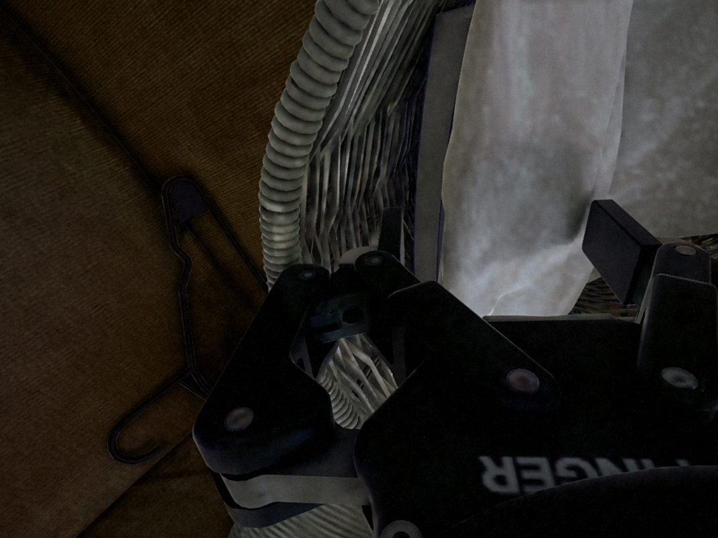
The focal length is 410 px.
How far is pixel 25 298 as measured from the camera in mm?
375

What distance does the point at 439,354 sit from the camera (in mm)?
81

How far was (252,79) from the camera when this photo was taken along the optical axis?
36.8 centimetres

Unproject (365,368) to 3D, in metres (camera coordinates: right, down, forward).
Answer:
(0.003, 0.043, 0.176)

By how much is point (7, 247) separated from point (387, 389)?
14.54 inches

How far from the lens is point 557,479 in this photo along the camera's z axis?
0.06m

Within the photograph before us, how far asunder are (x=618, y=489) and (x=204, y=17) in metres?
0.43

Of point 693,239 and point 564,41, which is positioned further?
point 693,239

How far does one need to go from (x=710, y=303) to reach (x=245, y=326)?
0.50 metres

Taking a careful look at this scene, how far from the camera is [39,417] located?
39.2 cm

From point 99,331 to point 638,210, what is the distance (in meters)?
0.46

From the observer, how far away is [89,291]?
40.6 cm

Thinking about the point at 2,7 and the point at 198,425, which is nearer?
the point at 198,425

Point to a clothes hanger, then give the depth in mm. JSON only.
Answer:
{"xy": [188, 199], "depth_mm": 450}

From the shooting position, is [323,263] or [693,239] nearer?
[323,263]

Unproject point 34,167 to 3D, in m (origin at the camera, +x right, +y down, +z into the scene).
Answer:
(-0.288, -0.090, 0.379)

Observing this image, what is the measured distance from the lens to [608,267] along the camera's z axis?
13.2cm

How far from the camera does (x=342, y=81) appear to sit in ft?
0.30
